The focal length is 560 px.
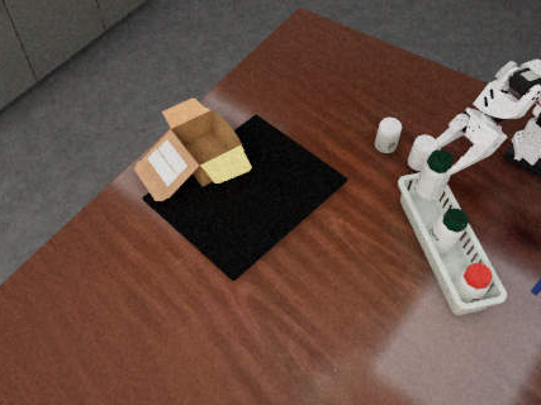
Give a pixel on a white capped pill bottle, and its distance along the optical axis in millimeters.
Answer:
(388, 124), 1048 millimeters

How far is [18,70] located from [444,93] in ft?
5.548

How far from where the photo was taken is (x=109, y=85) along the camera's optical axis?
91.75 inches

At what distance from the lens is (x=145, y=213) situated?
3.259 feet

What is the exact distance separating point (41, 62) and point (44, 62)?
1.9 centimetres

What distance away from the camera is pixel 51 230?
1.902m

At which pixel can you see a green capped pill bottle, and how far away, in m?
(425,185), 0.909 m

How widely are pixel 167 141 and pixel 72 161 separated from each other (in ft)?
3.947

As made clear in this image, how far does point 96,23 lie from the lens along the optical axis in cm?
240.3

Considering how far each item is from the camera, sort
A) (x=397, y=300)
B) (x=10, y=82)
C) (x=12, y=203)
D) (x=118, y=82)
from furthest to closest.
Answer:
(x=118, y=82), (x=10, y=82), (x=12, y=203), (x=397, y=300)

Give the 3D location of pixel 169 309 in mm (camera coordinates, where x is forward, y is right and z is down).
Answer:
(885, -161, 170)

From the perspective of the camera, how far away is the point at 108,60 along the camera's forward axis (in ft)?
7.954

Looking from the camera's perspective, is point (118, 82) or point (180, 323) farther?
point (118, 82)

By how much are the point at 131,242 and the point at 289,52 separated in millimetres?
576

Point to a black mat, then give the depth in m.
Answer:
(246,201), 1.004 m

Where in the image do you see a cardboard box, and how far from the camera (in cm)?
(186,158), 99.0 cm

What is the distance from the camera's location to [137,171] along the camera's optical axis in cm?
102.4

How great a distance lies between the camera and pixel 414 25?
2.583 meters

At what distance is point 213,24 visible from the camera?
101.41 inches

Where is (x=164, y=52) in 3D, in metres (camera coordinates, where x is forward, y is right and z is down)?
(2.458, -0.470, -0.662)

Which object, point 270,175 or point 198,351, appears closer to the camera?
point 198,351
